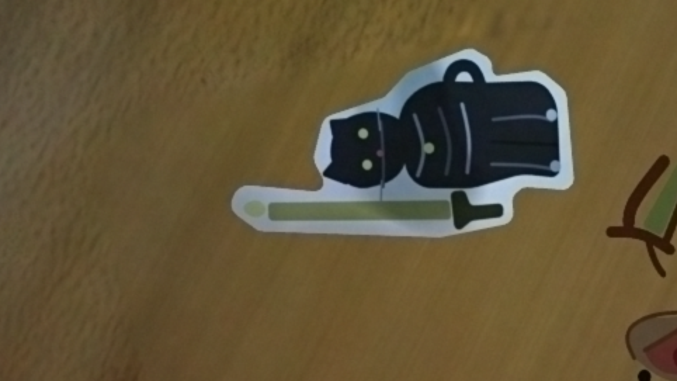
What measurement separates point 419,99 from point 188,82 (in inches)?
2.46

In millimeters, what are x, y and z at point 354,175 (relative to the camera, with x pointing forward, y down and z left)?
(358, -4, -4)

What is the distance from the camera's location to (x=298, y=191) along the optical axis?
0.354m

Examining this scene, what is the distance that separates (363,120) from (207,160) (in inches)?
1.71

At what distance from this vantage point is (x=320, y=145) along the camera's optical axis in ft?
1.169

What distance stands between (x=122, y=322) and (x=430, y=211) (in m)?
0.086

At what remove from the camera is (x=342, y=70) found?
360 mm

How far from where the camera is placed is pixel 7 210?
333 mm

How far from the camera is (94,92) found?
0.341 meters

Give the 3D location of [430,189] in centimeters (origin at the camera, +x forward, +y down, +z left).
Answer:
(36.4, 0.0, -2.4)

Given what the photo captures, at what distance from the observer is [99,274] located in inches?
13.30

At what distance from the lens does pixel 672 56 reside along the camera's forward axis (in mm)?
387

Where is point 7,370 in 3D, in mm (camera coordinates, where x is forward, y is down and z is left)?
(330, 44, 81)

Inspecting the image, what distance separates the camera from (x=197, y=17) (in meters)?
0.350

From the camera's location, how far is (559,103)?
377 mm
